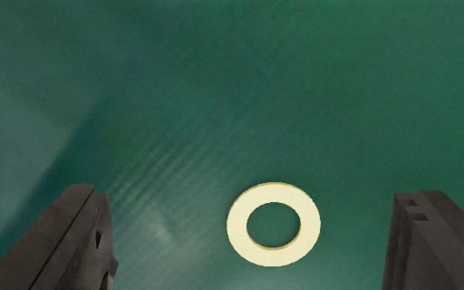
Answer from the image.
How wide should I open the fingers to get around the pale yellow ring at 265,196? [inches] 0.9
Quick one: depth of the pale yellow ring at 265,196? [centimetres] 12.3
